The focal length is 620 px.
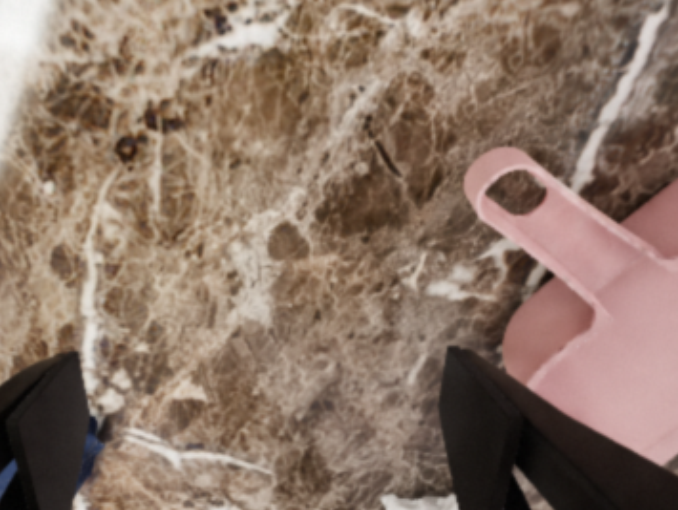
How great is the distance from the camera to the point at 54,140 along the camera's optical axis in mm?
202

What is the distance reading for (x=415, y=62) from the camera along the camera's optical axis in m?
0.200

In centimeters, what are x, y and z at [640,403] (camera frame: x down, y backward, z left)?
(6.1, -29.2, -12.6)

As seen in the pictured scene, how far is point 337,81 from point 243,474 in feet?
0.634

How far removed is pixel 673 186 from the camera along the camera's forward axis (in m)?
0.228

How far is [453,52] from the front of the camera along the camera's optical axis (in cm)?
20.0

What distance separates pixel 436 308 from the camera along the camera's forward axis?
0.257m

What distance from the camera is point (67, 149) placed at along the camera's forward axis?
8.04 inches

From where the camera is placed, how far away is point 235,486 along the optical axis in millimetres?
306

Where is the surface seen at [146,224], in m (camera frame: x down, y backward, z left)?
(-0.012, -0.224, 0.072)

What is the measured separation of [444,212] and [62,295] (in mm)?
150

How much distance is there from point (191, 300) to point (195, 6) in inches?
4.50

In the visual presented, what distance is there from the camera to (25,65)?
0.187m

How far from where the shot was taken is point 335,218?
0.754ft

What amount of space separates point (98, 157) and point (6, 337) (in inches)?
3.68

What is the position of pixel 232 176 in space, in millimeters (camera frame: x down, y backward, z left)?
(-29, -216, 39)

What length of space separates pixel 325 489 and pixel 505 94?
0.203 metres

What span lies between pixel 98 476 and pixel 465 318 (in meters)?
0.184
